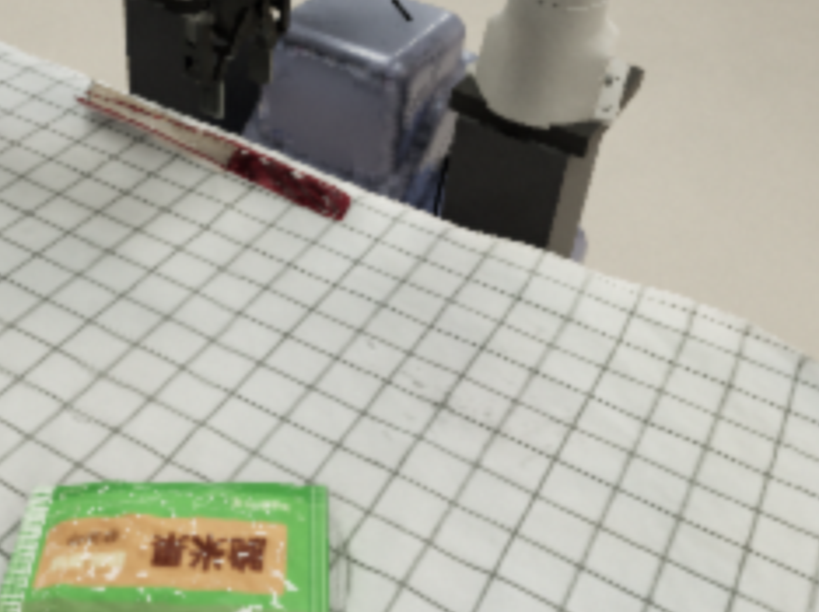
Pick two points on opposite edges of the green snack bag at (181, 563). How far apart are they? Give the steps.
True span ≈ 19.6 cm
Edge pixels: (10, 560), (328, 567)
Span in the image = √((328 − 10)² + (567 − 560)²) = 318 px
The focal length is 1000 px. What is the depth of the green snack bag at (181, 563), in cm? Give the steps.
Distance from the camera = focal length × true span / span in the image = 1000 × 19.6 / 318 = 61.6 cm
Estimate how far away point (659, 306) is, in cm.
90.6
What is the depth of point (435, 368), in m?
0.814
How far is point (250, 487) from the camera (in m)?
0.674
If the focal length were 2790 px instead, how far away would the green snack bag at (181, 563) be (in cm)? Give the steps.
Distance from the camera = focal length × true span / span in the image = 2790 × 19.6 / 318 = 172.0 cm
